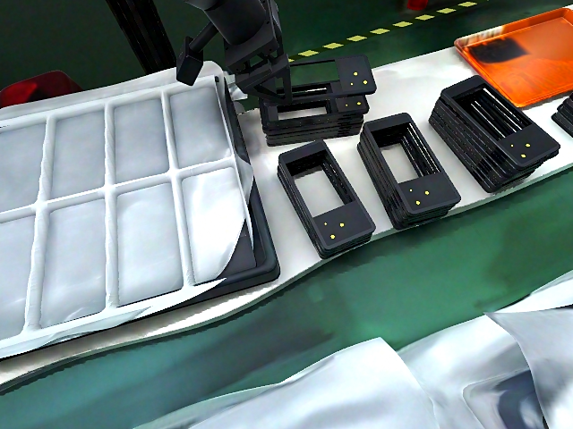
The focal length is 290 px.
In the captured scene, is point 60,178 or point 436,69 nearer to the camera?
point 60,178

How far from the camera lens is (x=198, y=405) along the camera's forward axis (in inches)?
13.61

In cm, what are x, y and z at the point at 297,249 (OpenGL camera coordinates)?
(1.6, -5.1, -42.2)

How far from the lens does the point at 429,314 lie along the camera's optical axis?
0.407 m

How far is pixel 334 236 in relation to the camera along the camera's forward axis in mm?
376

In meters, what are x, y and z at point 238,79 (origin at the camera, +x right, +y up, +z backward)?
(-0.057, 0.161, -0.350)

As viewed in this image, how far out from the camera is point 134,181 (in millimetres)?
426

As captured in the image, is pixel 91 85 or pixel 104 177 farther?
pixel 91 85

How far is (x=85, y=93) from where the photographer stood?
0.508 metres

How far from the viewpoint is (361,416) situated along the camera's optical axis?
31.3cm

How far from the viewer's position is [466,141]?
444 mm

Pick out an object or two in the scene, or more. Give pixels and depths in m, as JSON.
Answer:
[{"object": "white compartment tray", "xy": [161, 303], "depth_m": 0.351}]

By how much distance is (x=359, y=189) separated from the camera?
0.460 m

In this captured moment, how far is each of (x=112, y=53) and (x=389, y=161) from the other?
1.931 metres

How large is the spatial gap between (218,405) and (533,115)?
667mm

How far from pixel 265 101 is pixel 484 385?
1.385 feet

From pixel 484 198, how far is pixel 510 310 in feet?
0.531

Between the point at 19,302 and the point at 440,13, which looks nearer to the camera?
the point at 19,302
